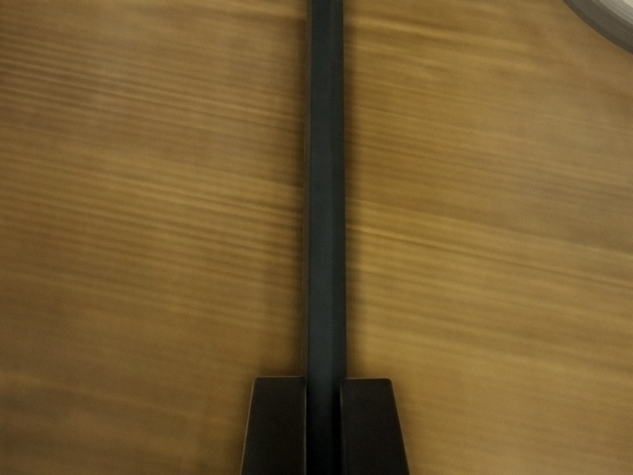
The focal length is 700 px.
**How far from the camera would you say pixel 610,129 is?**
approx. 13.2 cm

**Tell me the distance between the camera and pixel 311,2.**
approx. 12.6 cm

**From the camera, how far is pixel 567,114?**
approx. 13.3 cm

**How much distance separates the camera from pixel 272,240?**
approx. 12.3 cm

**Find the real distance, not the image one, between pixel 311,2 and pixel 595,64.**
approx. 5.7 cm

**From where this photo was taken, how far away is pixel 595,64?**
approx. 13.7 cm

